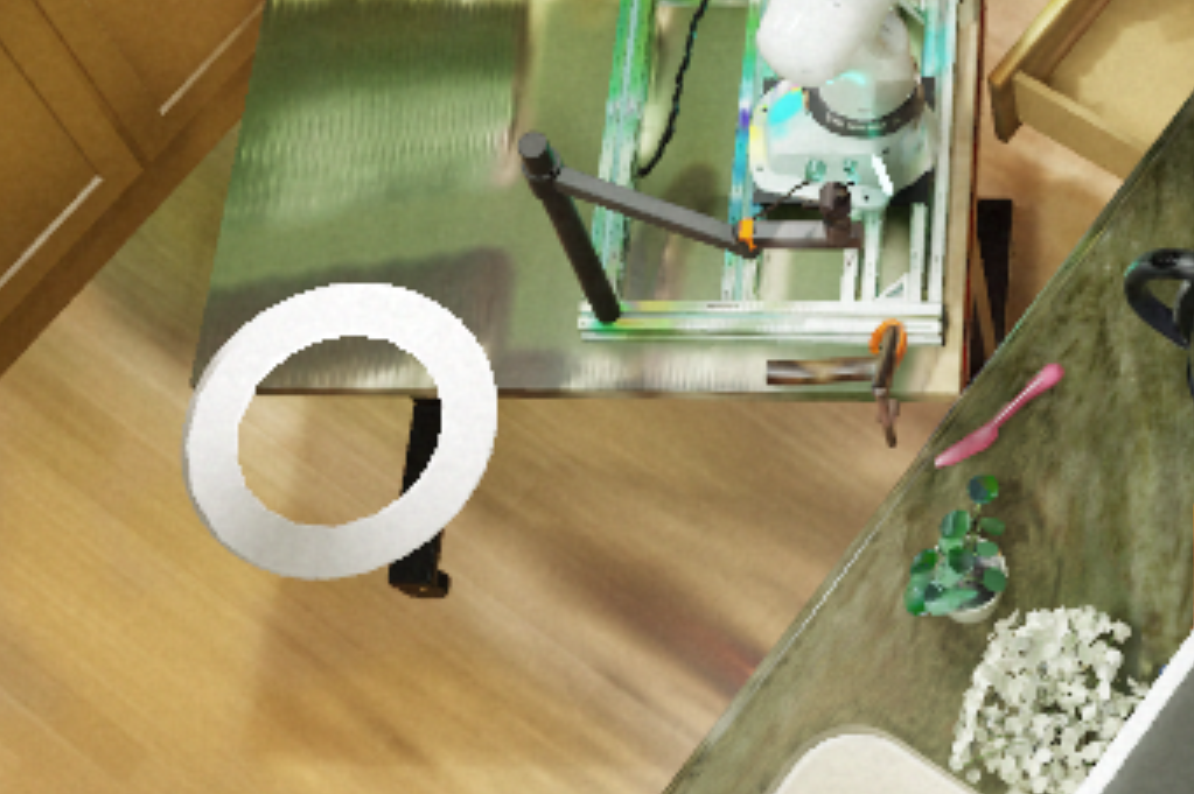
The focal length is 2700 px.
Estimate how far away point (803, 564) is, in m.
3.797
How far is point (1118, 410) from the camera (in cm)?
284.6
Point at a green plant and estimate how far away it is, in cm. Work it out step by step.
Position in the image: (964, 564)
Endpoints: (950, 615), (966, 511)
Size in pixels = sqrt((966 - 950)^2 + (615 - 511)^2) = 105 px
Real size: about 10.5 cm
Depth = focal length * real size / size in pixels = 2700 * 10.5 / 105 = 270.0 cm
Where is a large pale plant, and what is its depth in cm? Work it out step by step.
Position in the image: (1059, 736)
Endpoints: (991, 770), (1105, 612)
Size in pixels = sqrt((1105 - 991)^2 + (770 - 612)^2) = 195 px
Real size: about 18.4 cm
Depth = focal length * real size / size in pixels = 2700 * 18.4 / 195 = 254.8 cm
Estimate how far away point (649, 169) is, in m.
3.116
